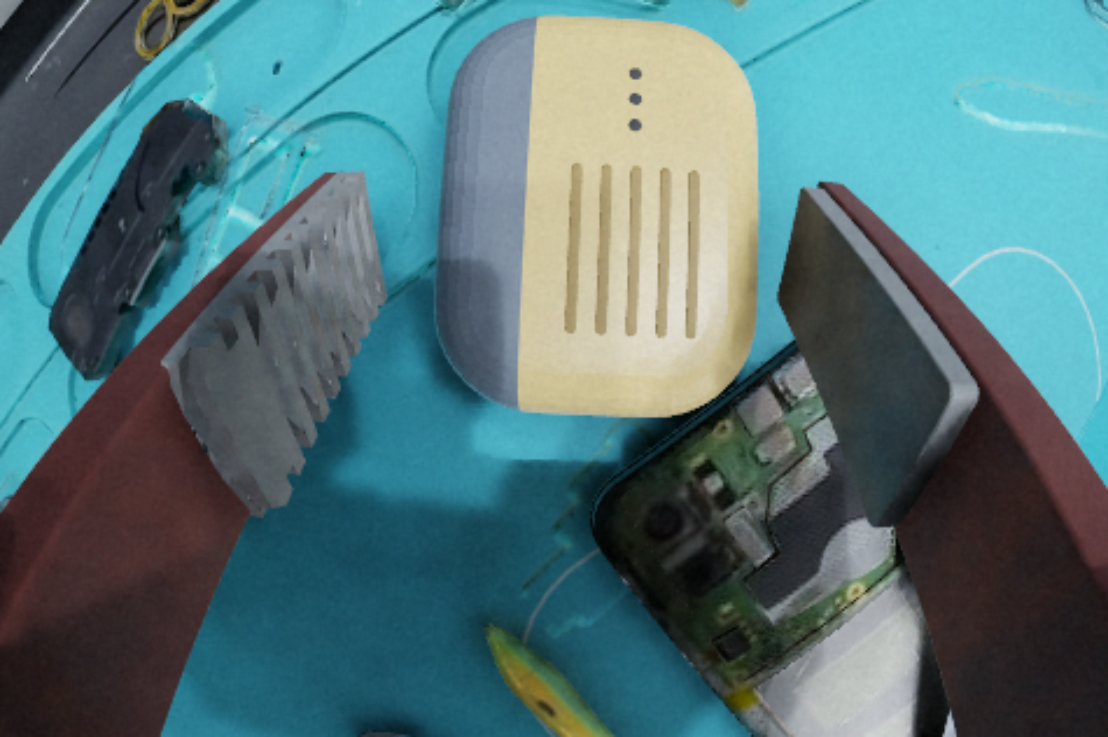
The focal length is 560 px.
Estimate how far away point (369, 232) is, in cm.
7.2
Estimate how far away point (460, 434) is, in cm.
9.7
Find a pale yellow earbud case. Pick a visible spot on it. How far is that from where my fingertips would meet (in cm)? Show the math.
Where the fingertips would meet: pixel (582, 235), depth ~ 7.4 cm
Pale yellow earbud case: pixel (628, 162), depth ~ 7.2 cm
Forward = object depth - fingertip depth = 7.2 - 7.4 = -0.2 cm
Right of the fingertips ~ 0.6 cm
Down from the fingertips ~ -1.0 cm
Straight-line distance = sqrt(forward**2 + right**2 + down**2) = sqrt((-0.2)**2 + 0.6**2 + (-1.0)**2) = 1.2 cm
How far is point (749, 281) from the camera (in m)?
0.07
